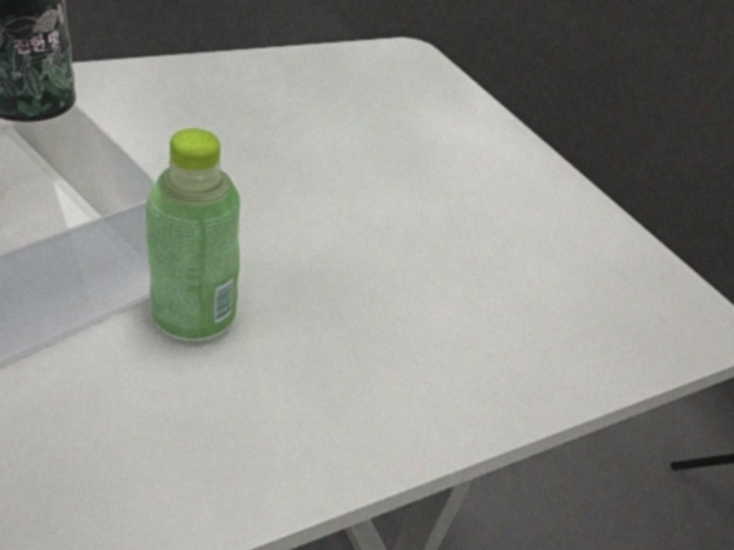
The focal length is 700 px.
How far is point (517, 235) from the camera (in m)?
0.658
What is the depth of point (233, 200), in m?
0.448
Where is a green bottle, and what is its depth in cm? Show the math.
Location: (207, 243)
Opposite edges: (147, 248), (239, 250)
Size in pixels = sqrt((239 - 147)**2 + (250 - 248)**2) = 92 px
Physical size ~ 6.1 cm
Depth = focal length * physical size / size in pixels = 700 * 6.1 / 92 = 46.4 cm
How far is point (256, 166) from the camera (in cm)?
68.3
